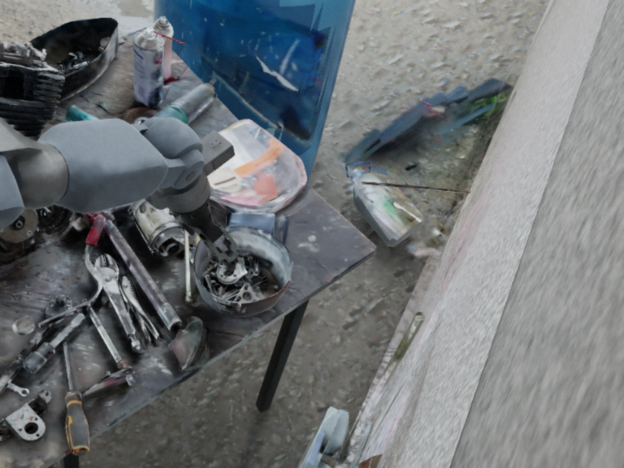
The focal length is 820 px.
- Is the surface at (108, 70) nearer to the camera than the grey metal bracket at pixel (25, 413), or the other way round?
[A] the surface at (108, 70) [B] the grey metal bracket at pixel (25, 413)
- B
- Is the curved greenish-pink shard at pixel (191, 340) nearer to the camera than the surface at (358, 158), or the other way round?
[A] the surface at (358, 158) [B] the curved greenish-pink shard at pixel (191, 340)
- B
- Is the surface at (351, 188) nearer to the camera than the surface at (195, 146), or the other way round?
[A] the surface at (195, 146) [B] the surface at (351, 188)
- A
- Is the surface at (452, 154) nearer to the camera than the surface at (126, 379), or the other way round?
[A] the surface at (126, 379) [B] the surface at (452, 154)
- A
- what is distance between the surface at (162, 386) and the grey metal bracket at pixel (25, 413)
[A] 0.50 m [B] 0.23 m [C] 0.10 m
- B
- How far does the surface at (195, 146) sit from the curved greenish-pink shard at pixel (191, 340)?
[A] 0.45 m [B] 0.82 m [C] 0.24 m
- A
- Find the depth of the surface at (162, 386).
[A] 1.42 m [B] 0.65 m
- A
